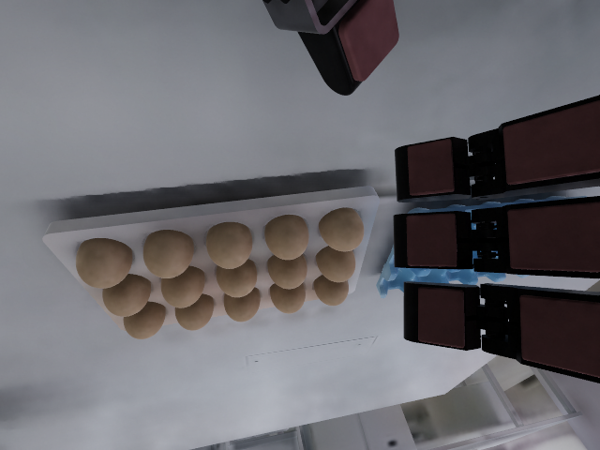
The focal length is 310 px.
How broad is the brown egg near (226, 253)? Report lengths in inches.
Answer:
1.6 in
